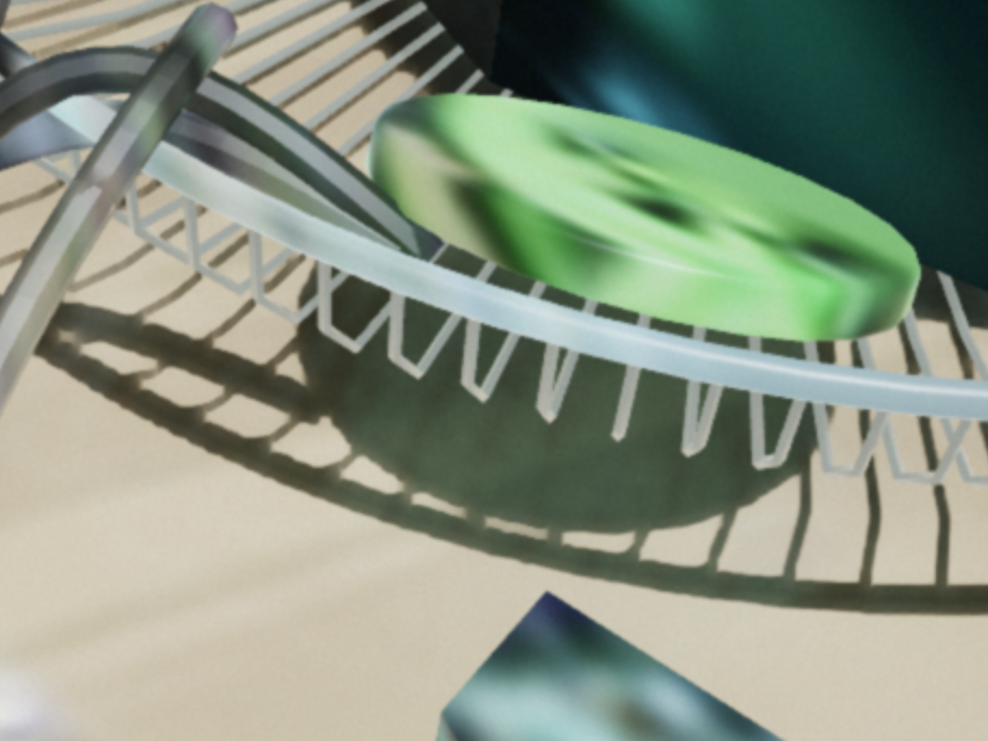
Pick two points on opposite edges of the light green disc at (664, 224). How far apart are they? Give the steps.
True size ≈ 6.5 cm
Endpoints: (368, 143), (913, 292)
Size in pixels = √((913 − 368)² + (292 − 143)²) = 565 px
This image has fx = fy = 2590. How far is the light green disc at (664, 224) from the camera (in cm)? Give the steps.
Depth = focal length × true size / size in pixels = 2590 × 6.5 / 565 = 29.8 cm
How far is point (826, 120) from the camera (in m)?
0.332
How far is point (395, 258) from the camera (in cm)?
28.7
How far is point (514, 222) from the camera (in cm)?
28.7
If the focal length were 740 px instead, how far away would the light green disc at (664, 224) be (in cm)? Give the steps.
Depth = focal length × true size / size in pixels = 740 × 6.5 / 565 = 8.5 cm
